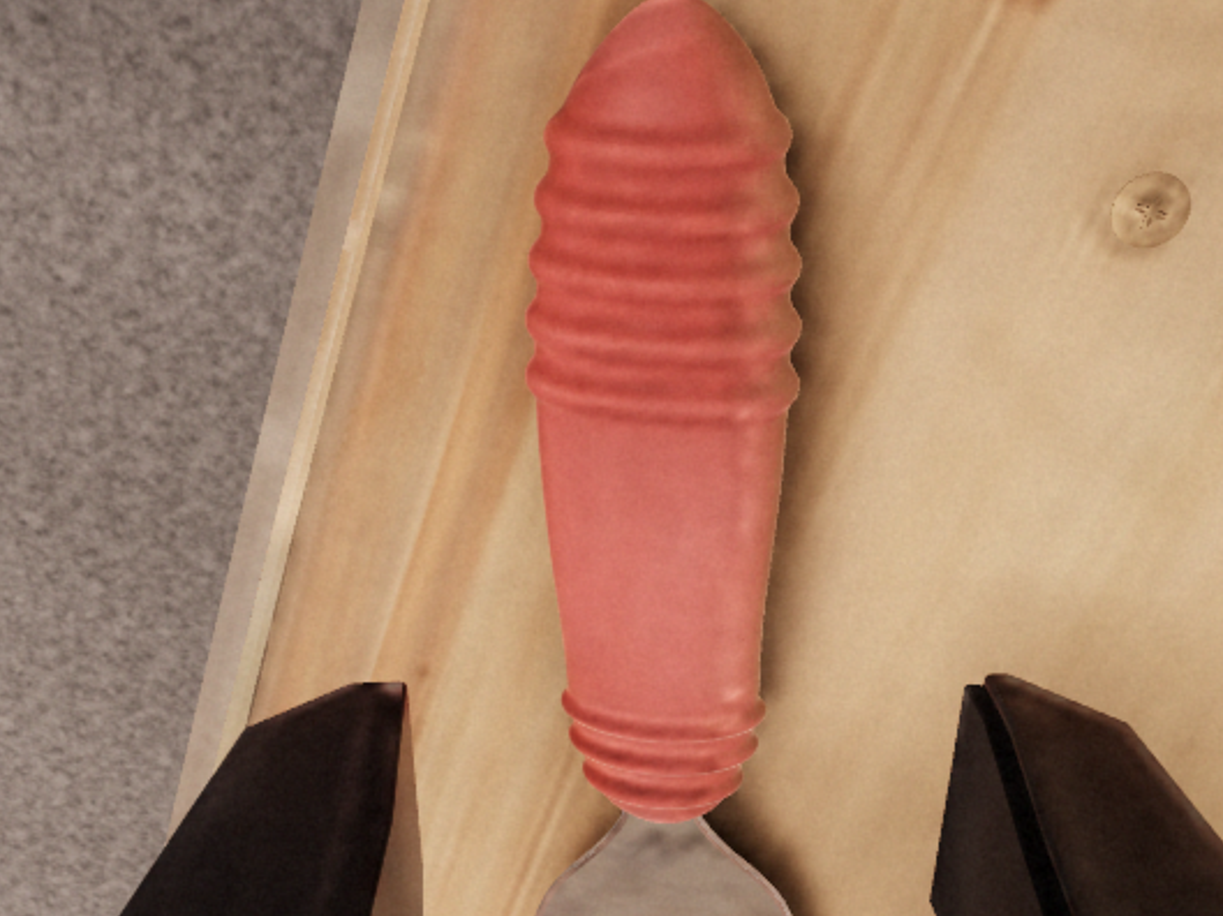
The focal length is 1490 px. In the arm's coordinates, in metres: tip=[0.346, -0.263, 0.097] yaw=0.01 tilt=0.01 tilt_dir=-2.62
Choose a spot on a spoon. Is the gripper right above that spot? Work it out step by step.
Spoon: pixel (694, 213)
Going straight down, the gripper lands at: (673, 611)
Offset right in the picture ~ 0.001 m
Offset up in the picture ~ 0.037 m
Picture right, in the arm's axes = (cos(yaw), sin(yaw)) = (cos(0.01), sin(0.01)) = (1.000, 0.010)
Picture up, in the arm's axes = (-sin(yaw), cos(yaw)) = (-0.010, 1.000)
Move = offset right * picture right + offset up * picture up = 0.001 * (1.000, 0.010) + 0.037 * (-0.010, 1.000) = (0.001, 0.037) m
Goal = tip + move = (0.346, -0.263) + (0.001, 0.037) = (0.347, -0.226) m
Length of the move = sqrt(0.001**2 + 0.037**2) = 0.037 m
Lined up (within 0.02 m)? 0.037 >= 0.02, so no
